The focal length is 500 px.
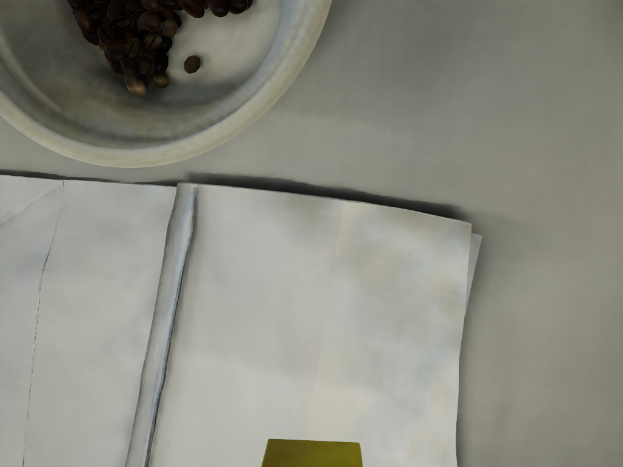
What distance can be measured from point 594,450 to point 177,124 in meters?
0.234

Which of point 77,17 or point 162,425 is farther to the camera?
point 162,425

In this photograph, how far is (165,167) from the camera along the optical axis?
240 millimetres

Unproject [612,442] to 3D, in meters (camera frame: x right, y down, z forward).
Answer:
(0.136, 0.095, 0.224)

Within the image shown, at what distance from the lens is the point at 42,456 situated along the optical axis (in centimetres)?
25.3

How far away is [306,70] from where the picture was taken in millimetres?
227

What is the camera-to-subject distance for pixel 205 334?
0.785 ft

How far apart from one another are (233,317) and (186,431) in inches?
2.56

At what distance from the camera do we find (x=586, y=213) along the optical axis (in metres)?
0.217

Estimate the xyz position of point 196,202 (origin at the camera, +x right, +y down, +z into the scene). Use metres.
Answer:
(-0.053, -0.014, 0.231)

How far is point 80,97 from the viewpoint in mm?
211

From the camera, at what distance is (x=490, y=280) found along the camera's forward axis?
0.225 metres

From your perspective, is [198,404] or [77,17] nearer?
[77,17]

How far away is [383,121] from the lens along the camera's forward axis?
22.5 centimetres

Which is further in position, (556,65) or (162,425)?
(162,425)

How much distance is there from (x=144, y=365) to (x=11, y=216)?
0.102 meters

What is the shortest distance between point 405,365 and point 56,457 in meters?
0.184
